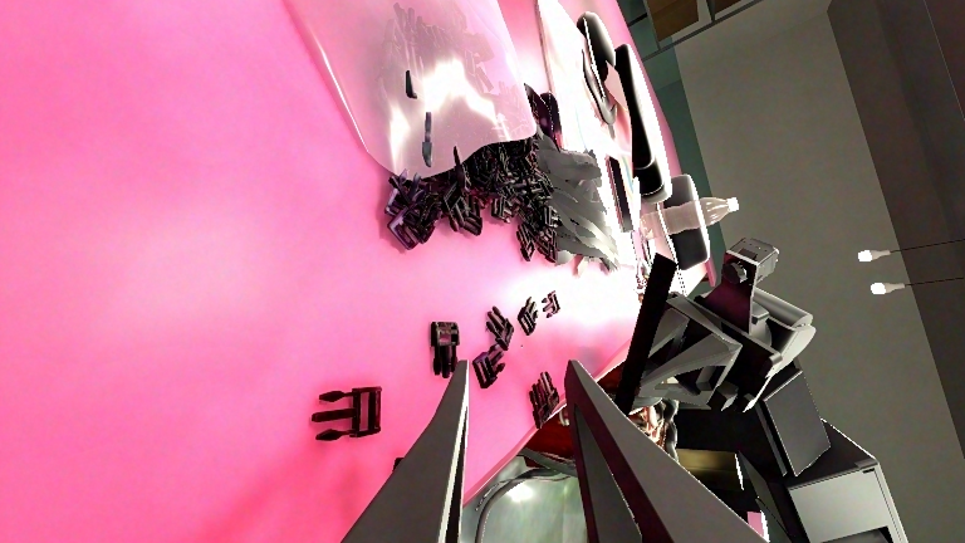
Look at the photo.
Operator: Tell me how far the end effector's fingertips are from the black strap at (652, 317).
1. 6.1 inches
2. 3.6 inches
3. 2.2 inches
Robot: 1
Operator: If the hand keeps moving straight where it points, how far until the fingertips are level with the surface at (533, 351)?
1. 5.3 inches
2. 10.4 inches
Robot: 1
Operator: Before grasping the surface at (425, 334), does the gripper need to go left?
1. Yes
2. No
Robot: 1
